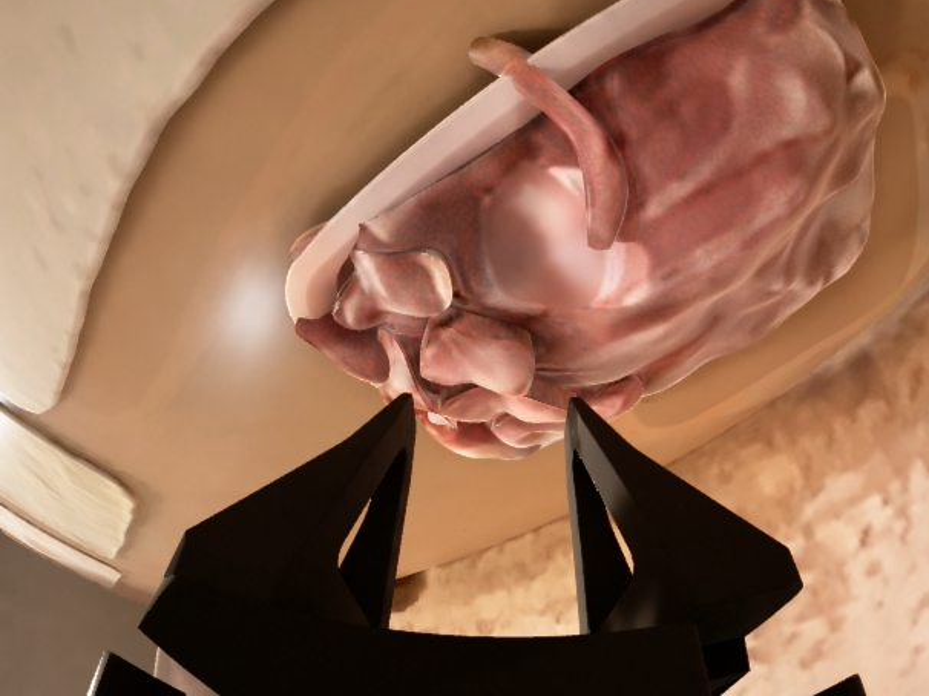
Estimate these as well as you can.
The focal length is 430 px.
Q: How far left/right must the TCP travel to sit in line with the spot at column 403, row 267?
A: Left by 1.0 in
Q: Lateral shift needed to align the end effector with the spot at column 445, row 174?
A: Left by 0.5 in
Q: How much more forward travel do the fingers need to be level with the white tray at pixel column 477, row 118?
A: About 0.8 in
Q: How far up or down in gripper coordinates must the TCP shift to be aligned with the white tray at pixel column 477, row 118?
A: Up by 3.0 in
